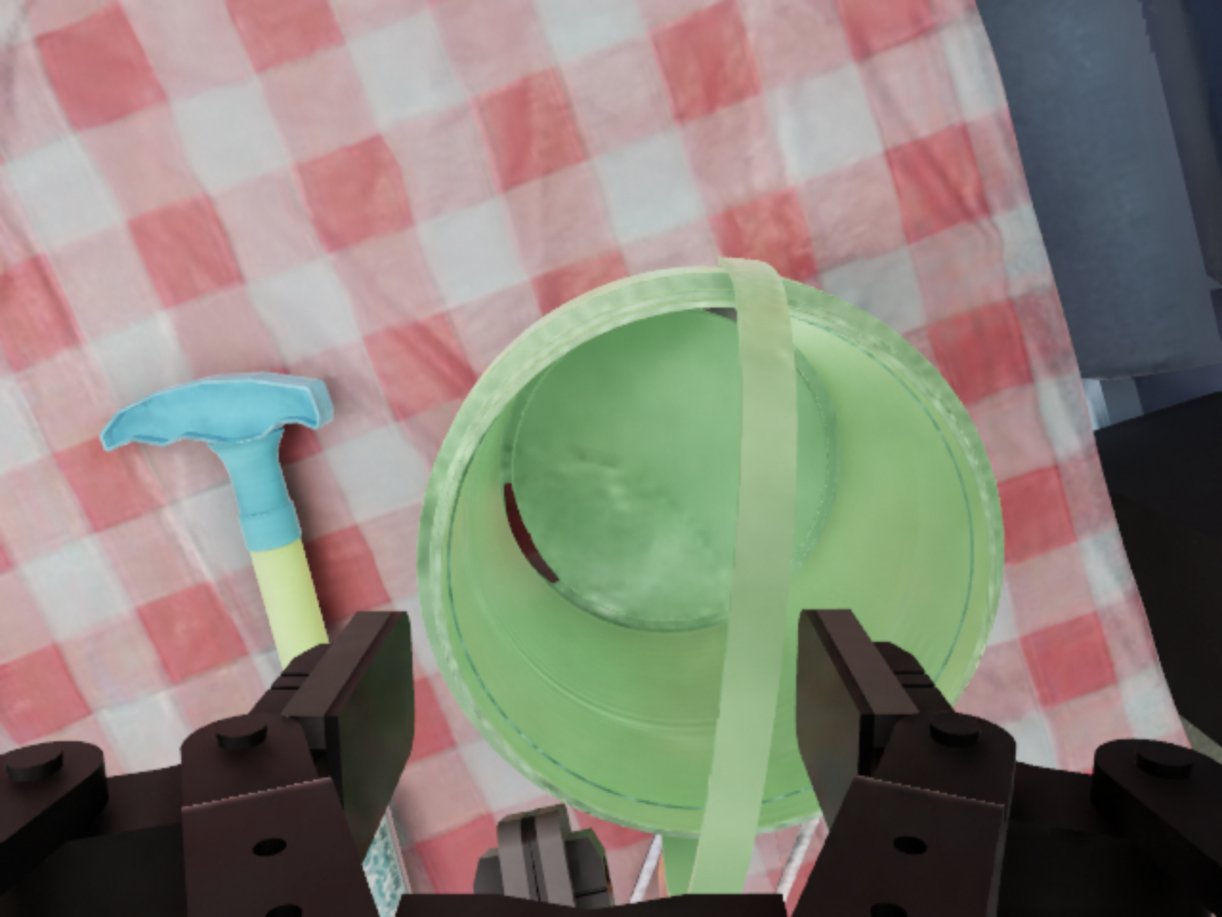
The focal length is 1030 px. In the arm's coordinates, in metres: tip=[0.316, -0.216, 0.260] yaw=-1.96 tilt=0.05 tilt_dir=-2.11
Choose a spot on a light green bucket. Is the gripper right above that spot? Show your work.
Light green bucket: pixel (640, 392)
Where the gripper would land: (584, 421)
Offset right in the image ≈ 0.020 m
Offset up in the image ≈ 0.010 m
Image right, in the arm's axes = (cos(yaw), sin(yaw)) = (cos(-1.96), sin(-1.96)) = (-0.379, -0.925)
Image up, in the arm's axes = (-sin(yaw), cos(yaw)) = (0.925, -0.379)
Move = offset right × image right + offset up × image up = 0.020 × (-0.379, -0.925) + 0.010 × (0.925, -0.379) = (0.002, -0.022) m
New position = tip + move = (0.316, -0.216) + (0.002, -0.022) = (0.318, -0.238) m
Length of the move = √(0.002² + (-0.022)²) = 0.022 m
Lined up (within 0.02 m)? 0.022 ≥ 0.02, so no
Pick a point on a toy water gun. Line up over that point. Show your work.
Toy water gun: pixel (220, 407)
Where the gripper would land: (584, 421)
Offset right in the image ≈ -0.120 m
Offset up in the image ≈ 0.009 m
Image right, in the arm's axes = (cos(yaw), sin(yaw)) = (cos(-1.96), sin(-1.96)) = (-0.379, -0.925)
Image up, in the arm's axes = (-sin(yaw), cos(yaw)) = (0.925, -0.379)
Move = offset right × image right + offset up × image up = -0.120 × (-0.379, -0.925) + 0.009 × (0.925, -0.379) = (0.054, 0.108) m
New position = tip + move = (0.316, -0.216) + (0.054, 0.108) = (0.370, -0.108) m
Length of the move = √(0.054² + 0.108²) = 0.121 m
Lined up to begin with (within 0.02 m)? 0.121 ≥ 0.02, so no
